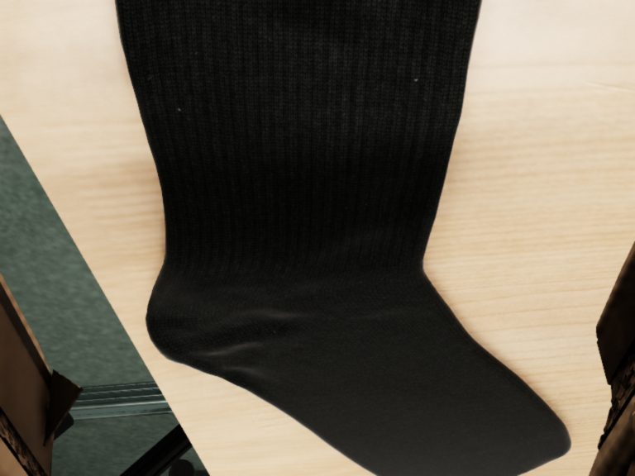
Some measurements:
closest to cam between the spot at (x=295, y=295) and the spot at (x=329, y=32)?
It's the spot at (x=329, y=32).
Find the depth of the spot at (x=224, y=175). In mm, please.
173 millimeters from the camera.
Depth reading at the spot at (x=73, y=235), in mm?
I'd say 194 millimeters.
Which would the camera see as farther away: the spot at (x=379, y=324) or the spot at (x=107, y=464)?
The spot at (x=107, y=464), by depth.
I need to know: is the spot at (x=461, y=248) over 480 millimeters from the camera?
no
